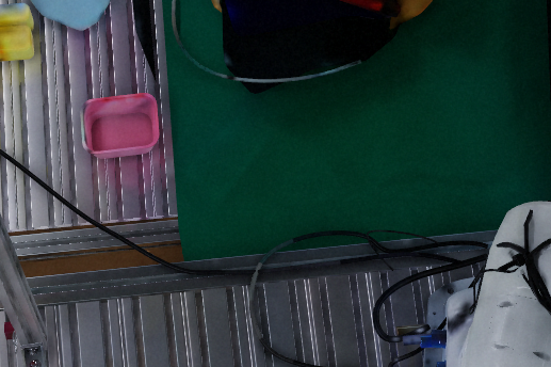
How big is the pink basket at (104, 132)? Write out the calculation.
Actual span ≈ 10.2 cm
Edges: (81, 130), (158, 121)
Span in pixels = sqrt((158 - 81)^2 + (130 - 121)^2) = 78 px
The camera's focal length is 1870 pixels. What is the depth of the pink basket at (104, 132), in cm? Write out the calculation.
Distance = focal length * actual span / span in pixels = 1870 * 10.2 / 78 = 244.5 cm
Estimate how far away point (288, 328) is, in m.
2.380
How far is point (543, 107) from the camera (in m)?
2.520
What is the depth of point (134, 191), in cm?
247.7
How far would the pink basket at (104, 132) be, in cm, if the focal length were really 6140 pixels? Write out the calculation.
Distance = focal length * actual span / span in pixels = 6140 * 10.2 / 78 = 802.9 cm
